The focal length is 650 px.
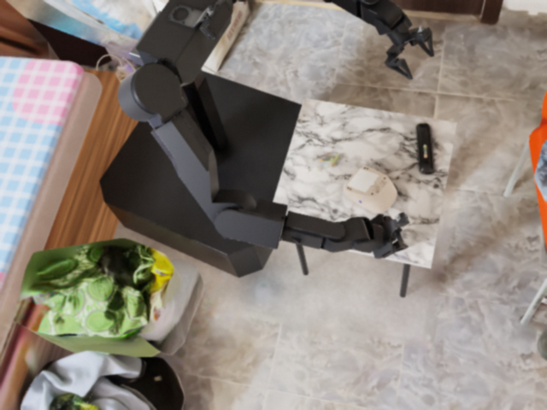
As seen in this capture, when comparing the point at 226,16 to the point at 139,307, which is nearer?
the point at 226,16

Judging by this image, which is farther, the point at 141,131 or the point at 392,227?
the point at 141,131

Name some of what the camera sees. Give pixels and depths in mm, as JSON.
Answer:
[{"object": "green patterned cloth", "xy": [115, 306], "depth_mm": 1883}, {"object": "stuffed bag", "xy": [172, 330], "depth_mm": 2050}, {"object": "black elongated slab", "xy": [425, 166], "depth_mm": 1861}, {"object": "blood pressure monitor", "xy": [385, 193], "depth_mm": 1791}]

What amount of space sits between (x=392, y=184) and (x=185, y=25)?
2.322 feet

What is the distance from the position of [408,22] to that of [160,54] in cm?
72.6

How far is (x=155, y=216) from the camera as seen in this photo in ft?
7.07

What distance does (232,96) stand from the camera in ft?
7.66

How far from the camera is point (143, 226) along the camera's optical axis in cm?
225.7

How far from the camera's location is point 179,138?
1.55 meters

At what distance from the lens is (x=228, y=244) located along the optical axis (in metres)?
2.08

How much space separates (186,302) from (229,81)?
0.81 metres

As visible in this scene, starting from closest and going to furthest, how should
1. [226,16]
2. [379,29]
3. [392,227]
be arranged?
1. [226,16]
2. [392,227]
3. [379,29]

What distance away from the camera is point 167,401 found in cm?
204.0

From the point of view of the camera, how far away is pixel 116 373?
1930mm

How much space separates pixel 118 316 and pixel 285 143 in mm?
797

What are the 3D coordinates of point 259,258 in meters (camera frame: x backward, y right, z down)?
(-2.168, -0.047, 0.177)

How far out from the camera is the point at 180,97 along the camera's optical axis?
153.4 cm

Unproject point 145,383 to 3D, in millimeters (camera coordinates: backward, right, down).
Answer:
(-2000, -391, 545)
